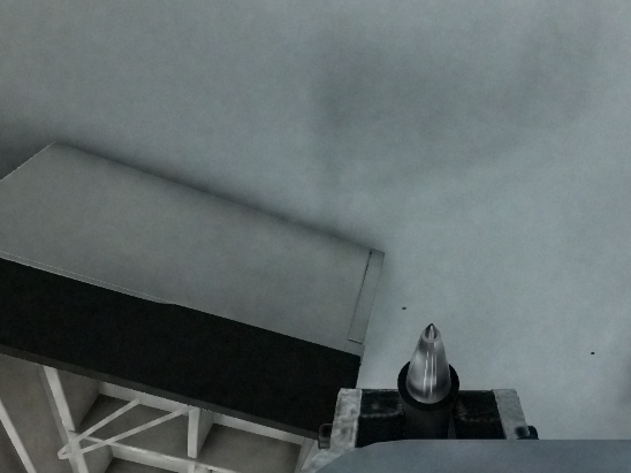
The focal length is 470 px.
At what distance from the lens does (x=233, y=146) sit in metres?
0.24

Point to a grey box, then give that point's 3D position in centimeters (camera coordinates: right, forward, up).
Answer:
[192, 343], at (-4.5, 19.3, -4.2)

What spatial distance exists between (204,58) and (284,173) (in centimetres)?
5.9

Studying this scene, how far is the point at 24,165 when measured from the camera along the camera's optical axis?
9.70 inches

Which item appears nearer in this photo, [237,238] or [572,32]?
[572,32]

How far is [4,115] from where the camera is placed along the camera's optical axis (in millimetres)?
262

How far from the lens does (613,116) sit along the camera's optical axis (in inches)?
6.93

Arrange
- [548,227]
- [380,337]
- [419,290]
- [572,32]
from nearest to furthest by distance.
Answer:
[572,32] → [548,227] → [419,290] → [380,337]

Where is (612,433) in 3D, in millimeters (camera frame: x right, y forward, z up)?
(225, 313, -150)

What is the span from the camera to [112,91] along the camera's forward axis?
23.6 cm

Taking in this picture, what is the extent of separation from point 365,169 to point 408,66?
53 millimetres

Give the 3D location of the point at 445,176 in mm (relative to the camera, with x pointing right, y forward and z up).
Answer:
(63, 215, 28)

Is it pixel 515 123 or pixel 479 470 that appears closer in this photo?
pixel 479 470

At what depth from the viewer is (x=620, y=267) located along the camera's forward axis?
220mm

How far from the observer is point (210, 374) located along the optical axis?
18.5cm

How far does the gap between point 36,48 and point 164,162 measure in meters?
0.07

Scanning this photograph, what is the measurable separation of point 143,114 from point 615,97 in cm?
20.7

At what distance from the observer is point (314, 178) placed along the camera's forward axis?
0.776 ft
